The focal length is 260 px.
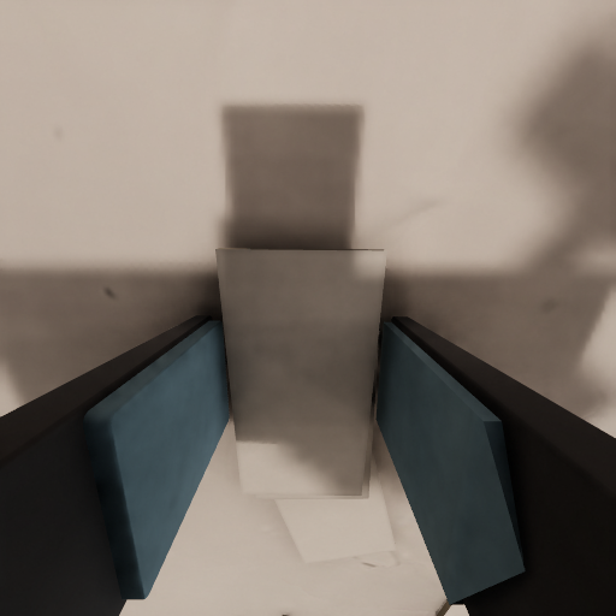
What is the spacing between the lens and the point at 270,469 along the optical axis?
7.4 cm

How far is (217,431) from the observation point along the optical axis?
6.1 cm

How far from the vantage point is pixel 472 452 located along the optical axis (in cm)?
3.0

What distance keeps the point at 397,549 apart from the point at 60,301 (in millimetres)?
143

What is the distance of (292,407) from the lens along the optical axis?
0.220 feet

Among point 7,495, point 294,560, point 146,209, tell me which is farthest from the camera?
point 294,560

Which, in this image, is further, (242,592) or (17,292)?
(242,592)

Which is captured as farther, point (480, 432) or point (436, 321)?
point (436, 321)

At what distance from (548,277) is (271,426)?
0.078 m

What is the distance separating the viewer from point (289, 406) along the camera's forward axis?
67 millimetres

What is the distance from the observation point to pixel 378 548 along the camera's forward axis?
97mm

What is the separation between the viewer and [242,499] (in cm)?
9.2

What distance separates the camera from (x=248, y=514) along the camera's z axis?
0.313 feet

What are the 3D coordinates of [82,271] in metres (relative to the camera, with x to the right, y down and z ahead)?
(-0.054, -0.009, 0.061)

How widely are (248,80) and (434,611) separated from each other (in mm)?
210

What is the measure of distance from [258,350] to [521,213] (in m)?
0.066

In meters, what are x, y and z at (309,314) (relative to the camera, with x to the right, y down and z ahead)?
(0.000, 0.002, 0.059)
